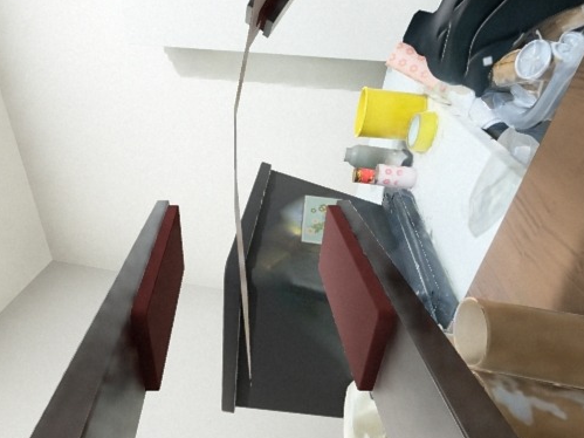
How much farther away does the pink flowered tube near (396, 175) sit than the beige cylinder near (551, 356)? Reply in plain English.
The offset in depth of the pink flowered tube near (396, 175) relative to the beige cylinder near (551, 356) is 67.8 centimeters.
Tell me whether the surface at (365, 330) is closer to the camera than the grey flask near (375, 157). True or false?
true
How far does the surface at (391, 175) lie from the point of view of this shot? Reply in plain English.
From where the picture was taken, the surface at (391, 175) is about 100.5 centimeters away.
